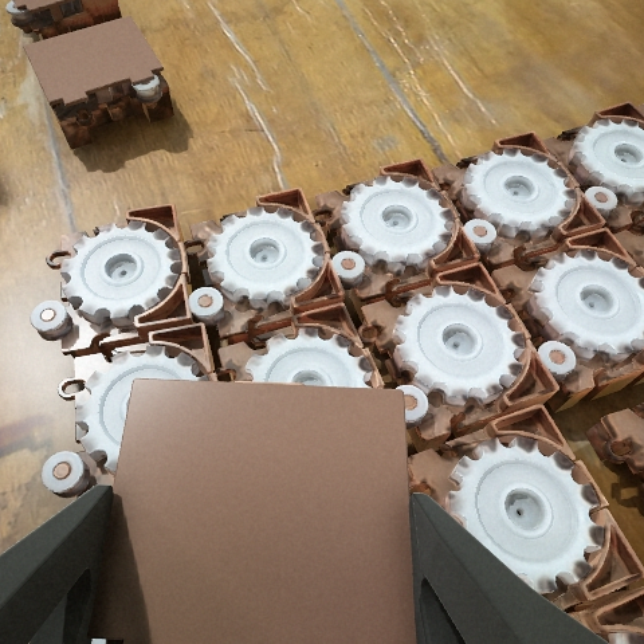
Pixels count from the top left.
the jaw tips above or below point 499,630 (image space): above
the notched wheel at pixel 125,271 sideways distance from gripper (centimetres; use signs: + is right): -6.0
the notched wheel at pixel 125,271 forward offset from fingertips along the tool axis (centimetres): 12.8
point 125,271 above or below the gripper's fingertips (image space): above
